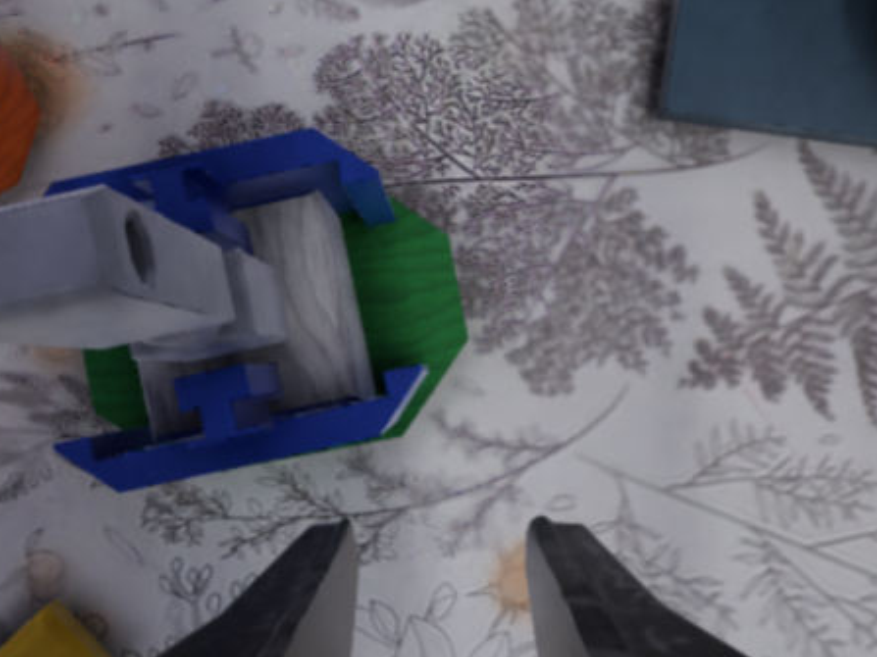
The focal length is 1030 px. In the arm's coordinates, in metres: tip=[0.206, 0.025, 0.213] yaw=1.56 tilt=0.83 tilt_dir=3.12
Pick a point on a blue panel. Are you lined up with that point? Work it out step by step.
Blue panel: pixel (256, 436)
Spot straight below the gripper: (444, 445)
Offset right in the image ~ -0.035 m
Offset up in the image ~ 0.009 m
Image right, in the arm's axes = (cos(yaw), sin(yaw)) = (cos(1.56), sin(1.56)) = (0.011, 1.000)
Image up, in the arm's axes = (-sin(yaw), cos(yaw)) = (-1.000, 0.011)
Move = offset right * image right + offset up * image up = -0.035 * (0.011, 1.000) + 0.009 * (-1.000, 0.011) = (-0.009, -0.035) m
Goal = tip + move = (0.206, 0.025) + (-0.009, -0.035) = (0.197, -0.010) m
Distance to move = sqrt((-0.009)**2 + (-0.035)**2) = 0.036 m
Lined up (within 0.02 m)? 0.036 >= 0.02, so no
